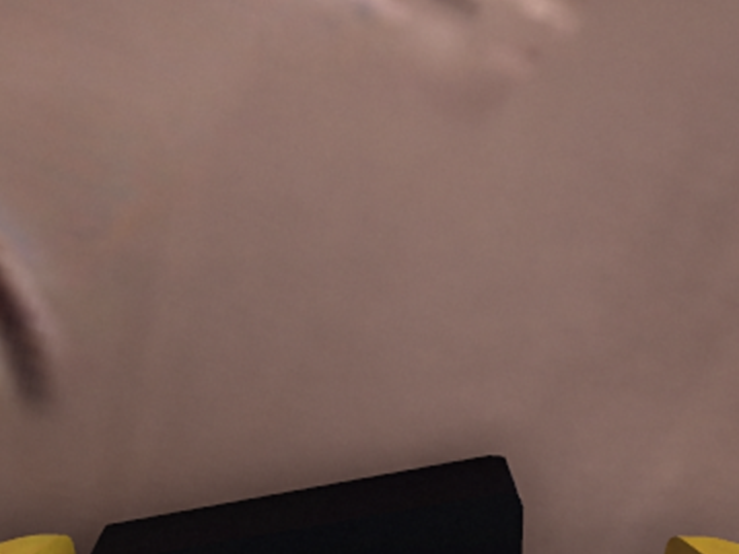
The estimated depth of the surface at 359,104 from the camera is 0.07 m.
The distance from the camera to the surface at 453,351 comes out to 0.08 m.
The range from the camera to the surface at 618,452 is 0.09 m.
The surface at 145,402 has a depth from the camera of 0.08 m.
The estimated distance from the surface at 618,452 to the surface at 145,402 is 0.07 m.
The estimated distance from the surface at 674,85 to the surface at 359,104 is 0.04 m.
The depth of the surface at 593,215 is 0.08 m.
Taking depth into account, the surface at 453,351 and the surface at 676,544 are 0.04 m apart.
